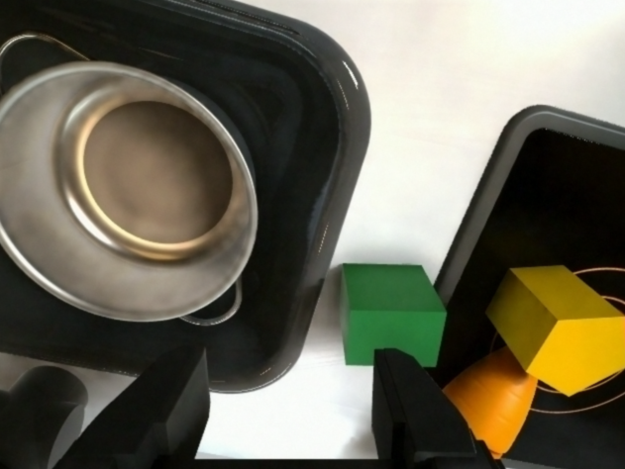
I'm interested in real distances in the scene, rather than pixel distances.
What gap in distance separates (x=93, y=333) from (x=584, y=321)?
0.22m

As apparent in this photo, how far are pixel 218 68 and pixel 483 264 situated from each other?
16.1 cm

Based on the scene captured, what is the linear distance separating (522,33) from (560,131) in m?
0.04

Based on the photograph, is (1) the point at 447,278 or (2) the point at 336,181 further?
(1) the point at 447,278

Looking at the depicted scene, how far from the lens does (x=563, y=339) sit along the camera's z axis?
5.95 inches

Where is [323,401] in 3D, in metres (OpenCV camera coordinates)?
(0.006, 0.092, 0.222)

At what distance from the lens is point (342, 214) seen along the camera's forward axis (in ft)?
0.56

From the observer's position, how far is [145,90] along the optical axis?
20.8 cm

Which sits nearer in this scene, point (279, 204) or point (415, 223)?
point (415, 223)

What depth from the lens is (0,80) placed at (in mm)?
169

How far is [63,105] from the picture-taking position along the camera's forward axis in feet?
0.66

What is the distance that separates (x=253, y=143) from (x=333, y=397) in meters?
0.14

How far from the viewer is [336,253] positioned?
0.18 metres

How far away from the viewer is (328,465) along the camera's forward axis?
8.9cm

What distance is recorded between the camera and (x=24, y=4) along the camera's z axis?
0.629 ft

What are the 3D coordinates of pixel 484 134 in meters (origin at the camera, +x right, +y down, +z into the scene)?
(0.070, -0.041, 0.164)

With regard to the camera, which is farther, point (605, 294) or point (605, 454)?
point (605, 454)
